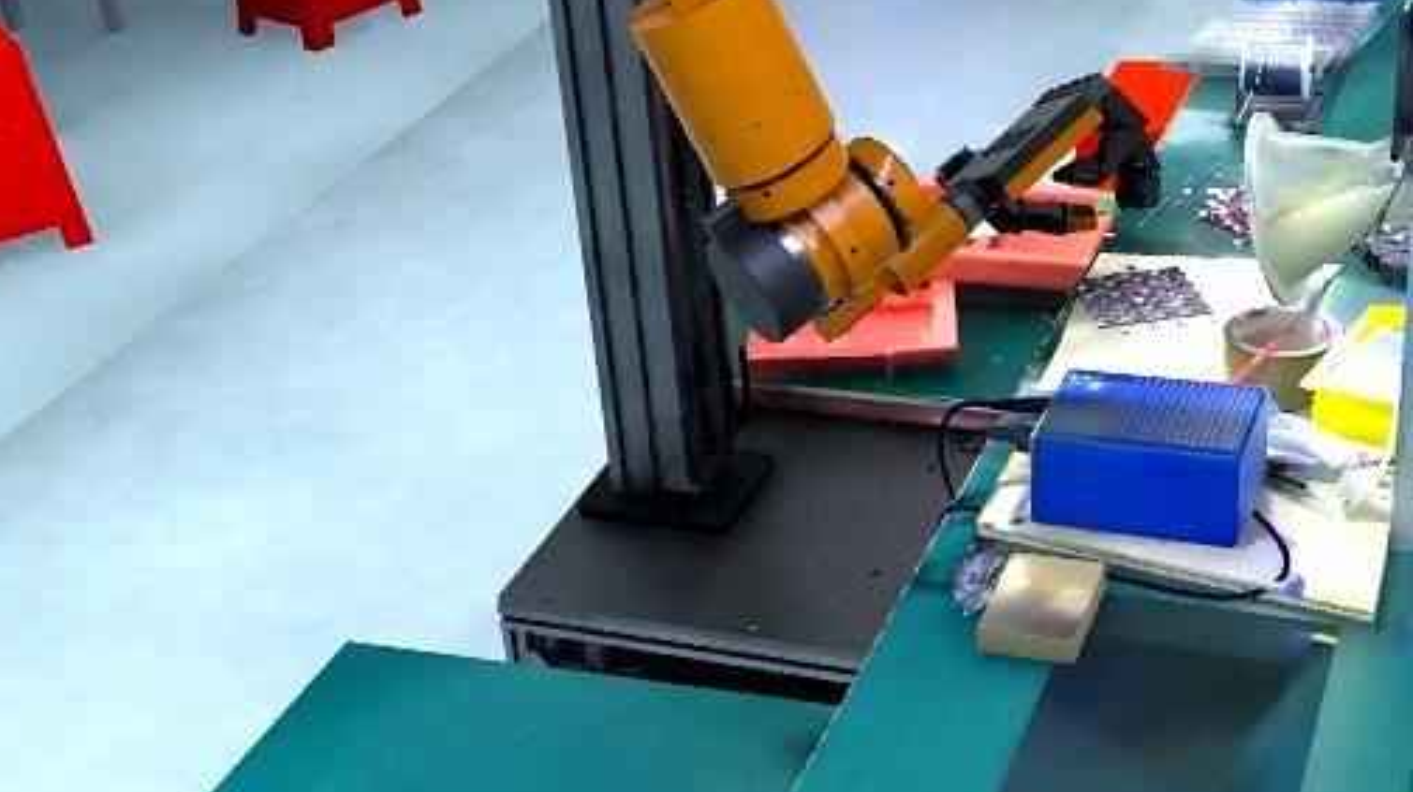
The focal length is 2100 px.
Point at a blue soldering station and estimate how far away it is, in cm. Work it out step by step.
Pixel: (1147, 425)
Edges: (1014, 445), (1266, 469)
Apparent size = sqrt((1266 - 1014)**2 + (469 - 445)**2) = 253 px
True size ~ 18.4 cm
Depth = focal length * true size / apparent size = 2100 * 18.4 / 253 = 152.7 cm
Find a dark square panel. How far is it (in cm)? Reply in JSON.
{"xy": [1175, 282], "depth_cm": 194.6}
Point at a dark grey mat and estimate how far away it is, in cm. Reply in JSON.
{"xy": [1133, 737], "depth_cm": 137.4}
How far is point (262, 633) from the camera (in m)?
3.10
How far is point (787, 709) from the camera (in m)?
2.05
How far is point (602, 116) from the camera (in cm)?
224.1
